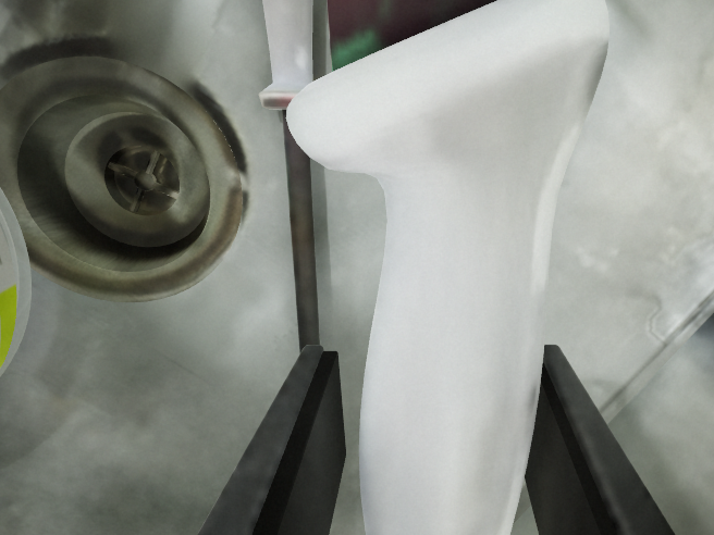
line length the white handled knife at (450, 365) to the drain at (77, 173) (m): 0.281
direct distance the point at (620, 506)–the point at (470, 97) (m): 0.056
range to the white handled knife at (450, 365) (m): 0.070
